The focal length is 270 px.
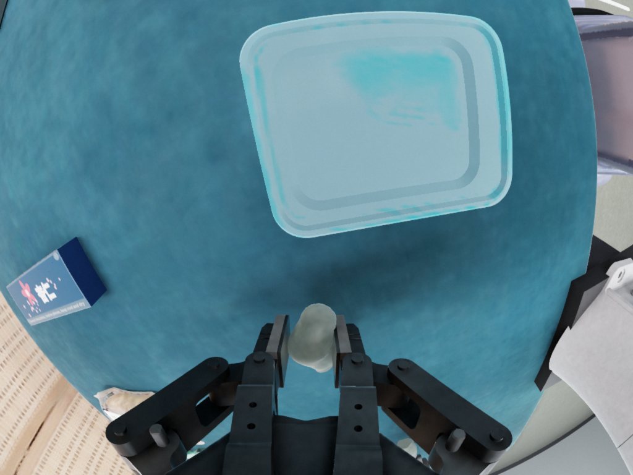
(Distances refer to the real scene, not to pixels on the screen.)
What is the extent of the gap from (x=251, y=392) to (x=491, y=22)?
22.2 centimetres

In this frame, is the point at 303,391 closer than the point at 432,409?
No

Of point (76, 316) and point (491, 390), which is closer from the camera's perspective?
point (76, 316)

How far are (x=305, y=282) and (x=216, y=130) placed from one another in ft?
0.355

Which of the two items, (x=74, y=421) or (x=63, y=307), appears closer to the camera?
(x=63, y=307)

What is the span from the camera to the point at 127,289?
182 mm

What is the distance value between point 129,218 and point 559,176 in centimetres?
30.8

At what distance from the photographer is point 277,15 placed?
0.363 feet

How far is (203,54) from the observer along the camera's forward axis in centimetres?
11.8

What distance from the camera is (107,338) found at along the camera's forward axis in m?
0.209

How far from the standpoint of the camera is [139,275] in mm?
176

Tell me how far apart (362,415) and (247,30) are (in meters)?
0.176

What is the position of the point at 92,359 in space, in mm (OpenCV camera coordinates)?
(-269, 146, 229)

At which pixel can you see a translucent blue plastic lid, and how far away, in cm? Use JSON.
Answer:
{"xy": [396, 85], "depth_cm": 12.5}

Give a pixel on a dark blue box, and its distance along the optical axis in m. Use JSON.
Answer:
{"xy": [32, 292], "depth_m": 0.158}

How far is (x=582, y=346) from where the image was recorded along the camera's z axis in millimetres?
166

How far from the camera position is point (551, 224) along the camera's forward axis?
0.521 ft

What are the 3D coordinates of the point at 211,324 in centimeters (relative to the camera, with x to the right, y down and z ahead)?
(-8.0, 6.7, 19.3)

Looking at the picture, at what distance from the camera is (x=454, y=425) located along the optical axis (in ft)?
0.216
